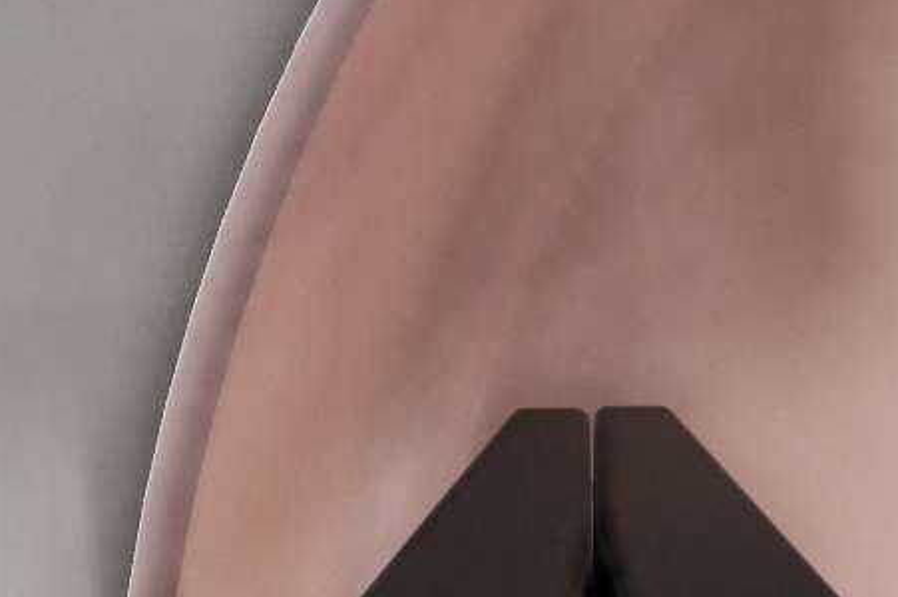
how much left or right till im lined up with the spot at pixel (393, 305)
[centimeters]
left: 1.2 centimeters
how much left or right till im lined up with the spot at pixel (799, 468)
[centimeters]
right: 1.5 centimeters
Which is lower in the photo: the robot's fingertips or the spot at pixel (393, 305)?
the robot's fingertips
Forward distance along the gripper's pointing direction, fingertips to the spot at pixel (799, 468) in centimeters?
approx. 1.7 centimeters
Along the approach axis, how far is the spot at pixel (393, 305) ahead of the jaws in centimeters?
approx. 1.2 centimeters
